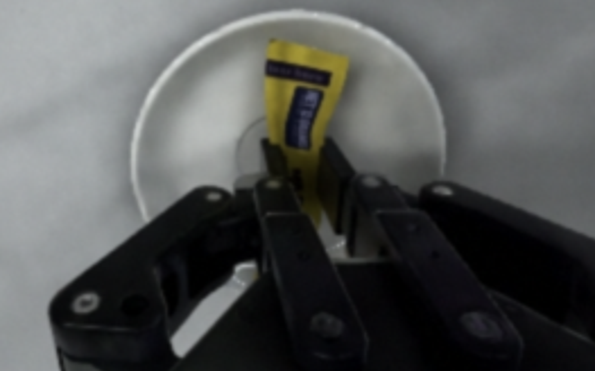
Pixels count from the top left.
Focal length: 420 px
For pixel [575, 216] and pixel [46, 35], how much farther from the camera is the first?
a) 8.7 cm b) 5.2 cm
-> a) 8.7 cm
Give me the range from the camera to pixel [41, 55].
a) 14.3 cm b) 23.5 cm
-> a) 14.3 cm
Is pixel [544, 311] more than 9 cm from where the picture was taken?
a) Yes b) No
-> a) Yes
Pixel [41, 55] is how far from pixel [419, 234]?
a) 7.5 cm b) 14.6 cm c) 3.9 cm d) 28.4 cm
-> b) 14.6 cm
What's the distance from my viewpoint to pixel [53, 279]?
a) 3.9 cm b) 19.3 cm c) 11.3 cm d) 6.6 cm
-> b) 19.3 cm
